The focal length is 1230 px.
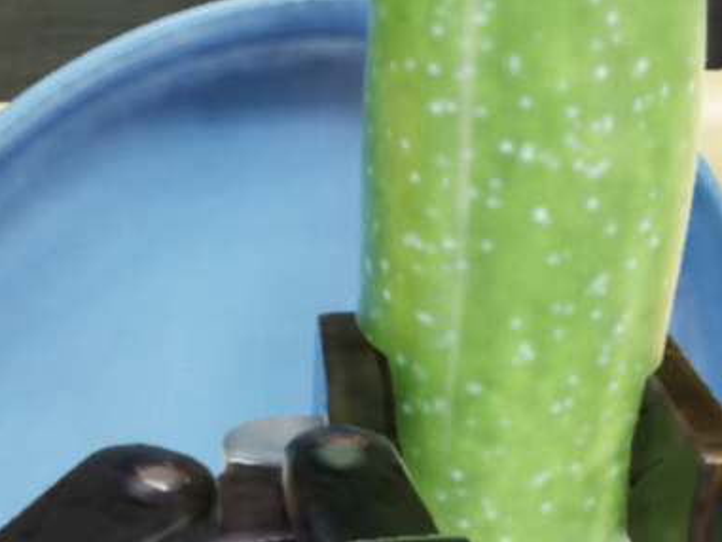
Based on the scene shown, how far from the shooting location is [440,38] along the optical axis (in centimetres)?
13.6

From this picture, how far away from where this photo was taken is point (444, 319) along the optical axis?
145 mm

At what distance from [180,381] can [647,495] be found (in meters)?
0.101

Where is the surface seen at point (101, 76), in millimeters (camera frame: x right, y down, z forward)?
(-42, -31, 195)

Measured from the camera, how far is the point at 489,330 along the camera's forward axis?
0.469ft

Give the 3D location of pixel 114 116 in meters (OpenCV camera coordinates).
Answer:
(-0.042, -0.026, 0.207)

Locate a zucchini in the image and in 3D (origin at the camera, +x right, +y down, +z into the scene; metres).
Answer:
(522, 266), at (0.018, -0.001, 0.140)

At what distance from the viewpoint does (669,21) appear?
0.136 m

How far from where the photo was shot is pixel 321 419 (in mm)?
144

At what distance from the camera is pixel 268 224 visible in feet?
0.731

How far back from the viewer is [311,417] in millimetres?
144

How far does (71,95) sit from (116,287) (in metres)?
0.037

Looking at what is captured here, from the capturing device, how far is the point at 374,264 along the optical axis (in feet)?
0.499
